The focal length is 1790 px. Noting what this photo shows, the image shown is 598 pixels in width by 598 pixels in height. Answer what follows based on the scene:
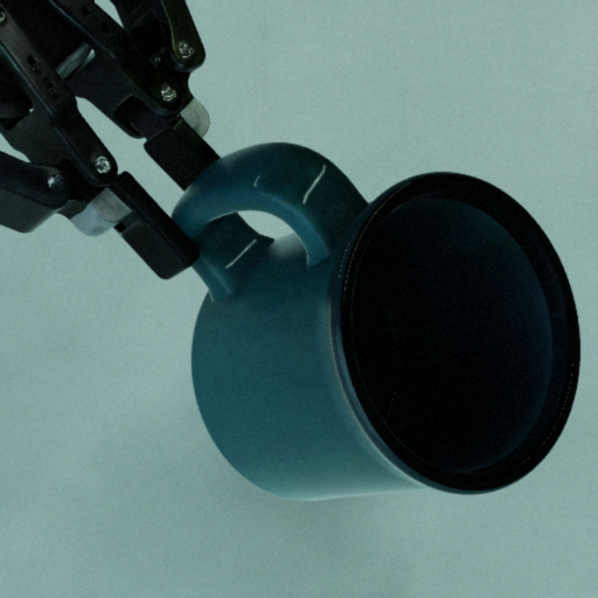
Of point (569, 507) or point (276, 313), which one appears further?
point (569, 507)

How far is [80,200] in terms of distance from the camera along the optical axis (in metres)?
0.585

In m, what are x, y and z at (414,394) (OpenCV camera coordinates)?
(0.042, 0.035, 0.656)

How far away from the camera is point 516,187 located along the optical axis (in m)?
0.781

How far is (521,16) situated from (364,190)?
139 millimetres

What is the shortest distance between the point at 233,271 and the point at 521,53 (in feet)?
0.927

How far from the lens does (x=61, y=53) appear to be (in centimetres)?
59.2

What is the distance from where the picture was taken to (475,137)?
802mm

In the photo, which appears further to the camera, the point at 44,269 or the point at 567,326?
the point at 44,269

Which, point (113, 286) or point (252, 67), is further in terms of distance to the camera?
point (252, 67)

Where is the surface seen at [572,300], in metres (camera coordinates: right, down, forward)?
(0.092, 0.001, 0.604)

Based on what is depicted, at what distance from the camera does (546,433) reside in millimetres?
588

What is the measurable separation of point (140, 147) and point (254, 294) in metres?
0.225

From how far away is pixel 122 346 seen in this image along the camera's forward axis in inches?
28.56

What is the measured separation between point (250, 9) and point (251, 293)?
30.0 centimetres

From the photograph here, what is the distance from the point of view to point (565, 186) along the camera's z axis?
781mm

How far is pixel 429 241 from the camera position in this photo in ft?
2.041
